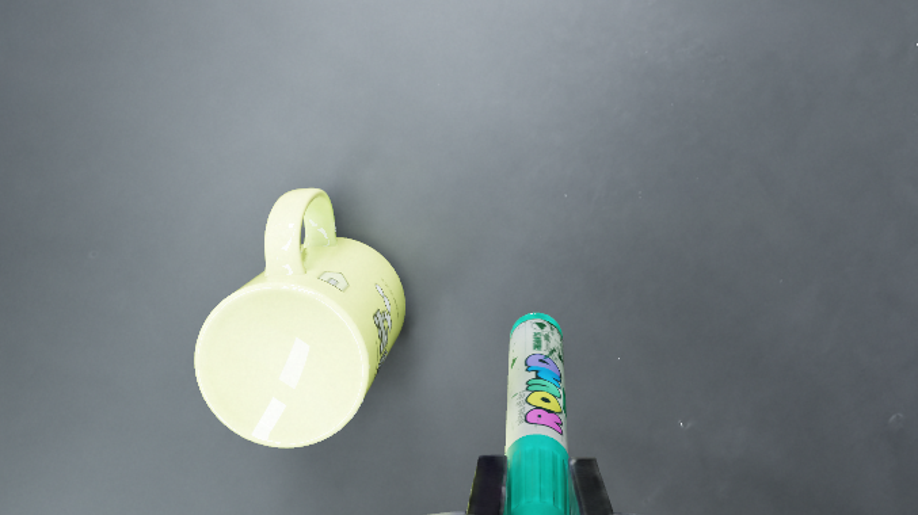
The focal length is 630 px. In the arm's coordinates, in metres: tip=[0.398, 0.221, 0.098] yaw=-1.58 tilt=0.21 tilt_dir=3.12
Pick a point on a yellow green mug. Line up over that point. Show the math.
Yellow green mug: pixel (338, 319)
Going straight down, the gripper lands at: (528, 349)
Offset right in the picture ≈ -0.090 m
Offset up in the picture ≈ -0.006 m, after correcting for the viewing angle (in raw pixels, the point is above the landing spot)
Picture right, in the arm's axes = (cos(yaw), sin(yaw)) = (cos(-1.58), sin(-1.58)) = (-0.009, -1.000)
Picture up, in the arm's axes = (-sin(yaw), cos(yaw)) = (1.000, -0.009)
Move = offset right · picture right + offset up · picture up = -0.090 · (-0.009, -1.000) + (-0.006) · (1.000, -0.009) = (-0.005, 0.090) m
Goal = tip + move = (0.398, 0.221) + (-0.005, 0.090) = (0.393, 0.311) m
Distance to move = √((-0.005)² + 0.090²) = 0.090 m
Lined up already (within 0.02 m)? 0.090 ≥ 0.02, so no
